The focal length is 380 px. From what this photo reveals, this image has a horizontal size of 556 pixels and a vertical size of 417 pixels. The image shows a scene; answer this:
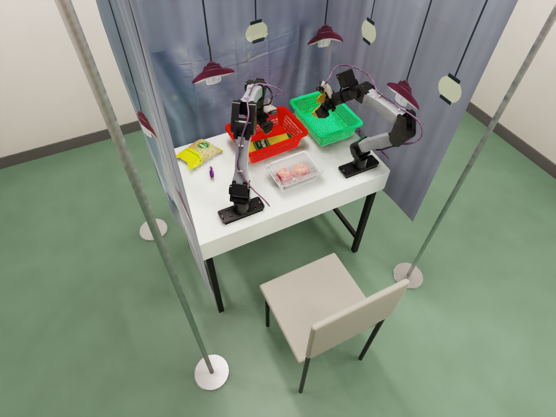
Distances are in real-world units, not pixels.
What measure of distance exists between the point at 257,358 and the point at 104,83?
2191mm

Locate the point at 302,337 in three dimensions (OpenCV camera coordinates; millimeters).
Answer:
(105, 551, 1627)

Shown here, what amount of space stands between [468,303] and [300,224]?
3.643 feet

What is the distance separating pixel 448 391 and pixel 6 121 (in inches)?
126.85

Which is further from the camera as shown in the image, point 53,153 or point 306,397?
point 53,153

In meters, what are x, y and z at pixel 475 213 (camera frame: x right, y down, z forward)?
(1.375, 0.032, 2.649)

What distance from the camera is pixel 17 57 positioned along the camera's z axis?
2.403m

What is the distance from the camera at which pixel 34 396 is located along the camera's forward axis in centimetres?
187.2

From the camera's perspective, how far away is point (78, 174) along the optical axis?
2.829 meters

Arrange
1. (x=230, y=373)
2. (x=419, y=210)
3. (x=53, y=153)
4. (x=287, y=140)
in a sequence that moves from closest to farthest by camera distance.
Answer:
(x=287, y=140)
(x=230, y=373)
(x=419, y=210)
(x=53, y=153)

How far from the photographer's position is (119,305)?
2181 millimetres

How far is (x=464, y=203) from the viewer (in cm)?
270.1

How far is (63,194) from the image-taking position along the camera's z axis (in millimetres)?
2703

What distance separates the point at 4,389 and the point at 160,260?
98.0cm

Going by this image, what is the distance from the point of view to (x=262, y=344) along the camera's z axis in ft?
6.727

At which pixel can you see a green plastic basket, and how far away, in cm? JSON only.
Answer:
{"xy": [349, 133], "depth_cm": 202.0}

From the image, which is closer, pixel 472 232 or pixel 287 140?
pixel 287 140

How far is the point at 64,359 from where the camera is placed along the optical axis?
1.987 m
